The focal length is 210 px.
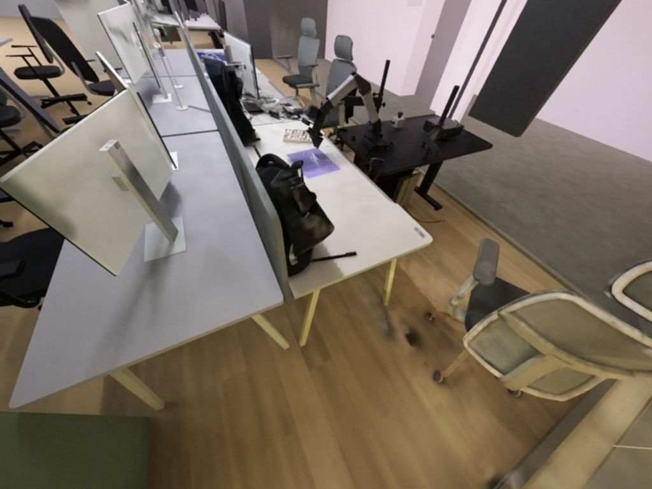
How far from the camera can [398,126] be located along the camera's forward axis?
1836 millimetres

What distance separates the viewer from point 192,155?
1.45 m

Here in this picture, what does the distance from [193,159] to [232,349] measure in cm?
125.9

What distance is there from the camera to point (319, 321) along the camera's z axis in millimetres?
1507

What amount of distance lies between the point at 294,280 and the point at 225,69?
1.33 m

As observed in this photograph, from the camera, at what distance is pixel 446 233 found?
2.17 metres

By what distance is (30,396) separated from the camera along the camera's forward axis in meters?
0.60

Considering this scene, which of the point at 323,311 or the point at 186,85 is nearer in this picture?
the point at 323,311

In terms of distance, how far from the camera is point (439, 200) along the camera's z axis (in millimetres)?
2526

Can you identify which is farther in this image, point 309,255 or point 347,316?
point 347,316

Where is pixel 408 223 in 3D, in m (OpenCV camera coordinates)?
(0.446, -0.115, 1.162)

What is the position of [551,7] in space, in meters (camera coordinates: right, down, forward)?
(1.556, -1.635, 1.480)

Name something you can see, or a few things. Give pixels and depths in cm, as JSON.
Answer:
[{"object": "chair", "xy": [525, 346], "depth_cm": 94.8}]

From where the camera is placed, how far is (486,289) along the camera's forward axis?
125.5cm

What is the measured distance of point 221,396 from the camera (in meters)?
1.20

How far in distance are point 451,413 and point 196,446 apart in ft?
4.48

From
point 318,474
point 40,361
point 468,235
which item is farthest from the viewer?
point 468,235

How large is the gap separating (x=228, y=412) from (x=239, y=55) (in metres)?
2.71
